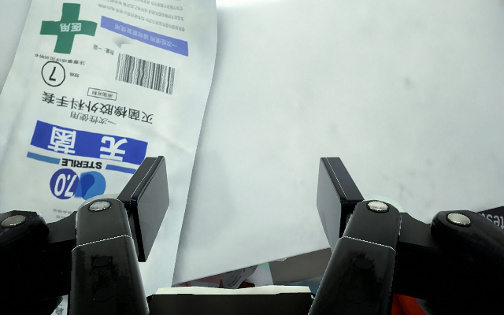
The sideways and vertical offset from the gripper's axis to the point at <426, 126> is 123 mm right and 10 mm down.
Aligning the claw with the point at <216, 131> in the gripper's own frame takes 21 mm left and 13 mm down.
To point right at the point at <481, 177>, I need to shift 155 mm right and 39 mm down.
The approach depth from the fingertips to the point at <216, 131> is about 99 mm.
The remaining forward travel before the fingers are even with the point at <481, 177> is 82 mm.
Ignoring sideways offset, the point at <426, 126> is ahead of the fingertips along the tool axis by 103 mm.
